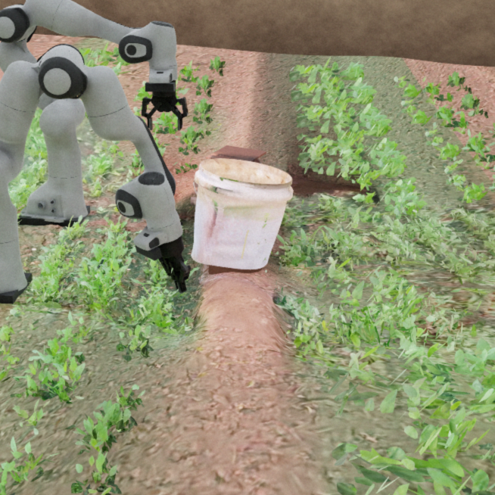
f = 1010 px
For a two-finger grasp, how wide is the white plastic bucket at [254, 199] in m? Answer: 0.24
